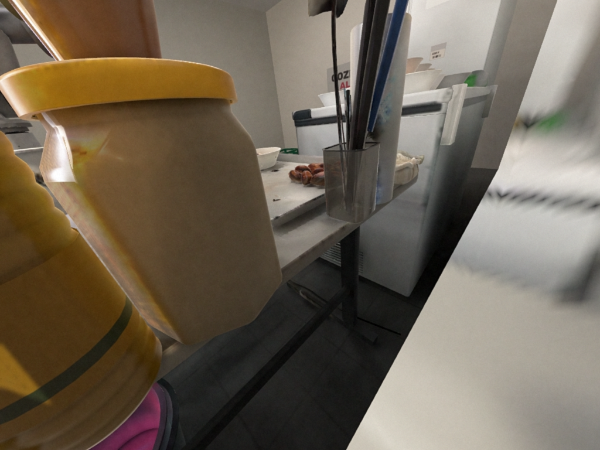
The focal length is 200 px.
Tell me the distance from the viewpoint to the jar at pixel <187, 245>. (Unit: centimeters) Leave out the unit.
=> 12.3
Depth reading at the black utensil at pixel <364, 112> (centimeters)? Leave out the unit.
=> 23.1
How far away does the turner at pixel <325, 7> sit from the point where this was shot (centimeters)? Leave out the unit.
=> 16.6
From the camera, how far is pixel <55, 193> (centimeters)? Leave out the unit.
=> 11.5
